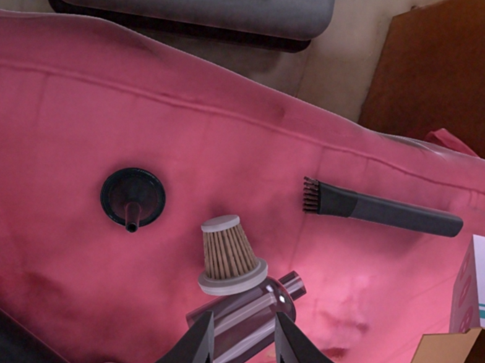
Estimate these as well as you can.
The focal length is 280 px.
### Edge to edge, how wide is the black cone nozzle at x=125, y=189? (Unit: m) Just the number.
0.041

